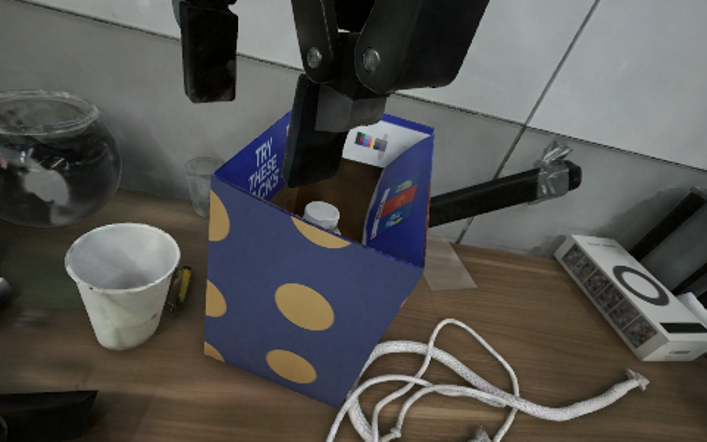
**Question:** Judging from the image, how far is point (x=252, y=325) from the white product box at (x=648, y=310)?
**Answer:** Roughly 600 millimetres.

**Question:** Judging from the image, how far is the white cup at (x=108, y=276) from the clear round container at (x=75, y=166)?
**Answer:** Roughly 156 millimetres.

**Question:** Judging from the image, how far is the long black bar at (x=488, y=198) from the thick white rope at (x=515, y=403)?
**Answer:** Roughly 322 millimetres.

